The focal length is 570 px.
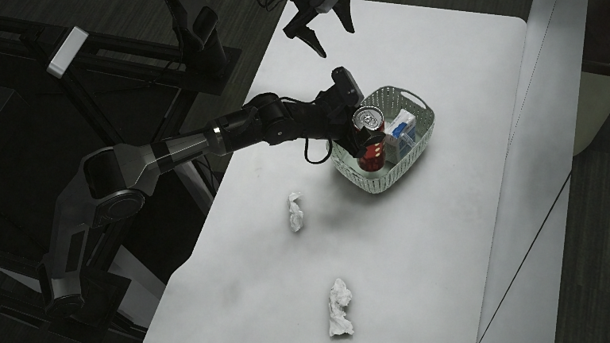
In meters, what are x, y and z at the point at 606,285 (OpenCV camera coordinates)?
(0.922, 0.349, 1.750)

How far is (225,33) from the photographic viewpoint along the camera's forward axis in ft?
8.227

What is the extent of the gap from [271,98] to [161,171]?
0.648ft

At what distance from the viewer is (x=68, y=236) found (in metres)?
0.862

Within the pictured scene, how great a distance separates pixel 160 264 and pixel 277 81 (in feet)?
1.875

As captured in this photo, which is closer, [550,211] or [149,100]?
[550,211]

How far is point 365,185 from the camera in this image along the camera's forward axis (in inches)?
44.51

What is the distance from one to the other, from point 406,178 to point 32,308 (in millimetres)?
802

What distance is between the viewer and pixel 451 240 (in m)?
1.109

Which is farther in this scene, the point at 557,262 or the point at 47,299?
the point at 47,299

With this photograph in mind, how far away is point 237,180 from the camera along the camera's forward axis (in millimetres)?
1246

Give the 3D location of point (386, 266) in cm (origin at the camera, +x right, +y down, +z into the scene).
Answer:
(15.7, 18.3, 110.2)

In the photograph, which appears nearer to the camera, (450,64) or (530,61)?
(530,61)

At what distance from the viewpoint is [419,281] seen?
42.44 inches

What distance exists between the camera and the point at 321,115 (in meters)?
0.918

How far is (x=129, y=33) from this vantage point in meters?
2.592

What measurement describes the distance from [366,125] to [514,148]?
27.0 cm

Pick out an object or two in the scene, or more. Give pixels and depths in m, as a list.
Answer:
- white crumpled tissue (341, 292): 1.049 m
